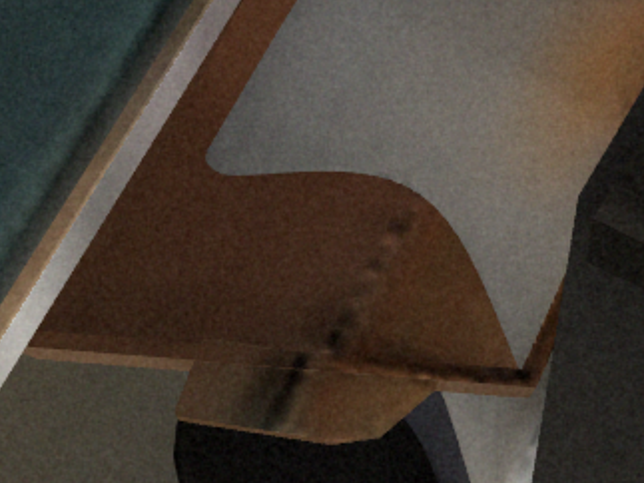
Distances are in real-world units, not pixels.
Pixel x=587, y=190 and pixel x=639, y=212: distance?
Answer:
30mm
Need depth of pixel x=639, y=212 from the camera.
Answer:
598mm
I'd like to know which is nearer the camera: pixel x=621, y=454 or pixel x=435, y=472.
Answer:
pixel x=621, y=454
How far does pixel x=587, y=190 lie from the point of view of this shot?
Answer:
626mm
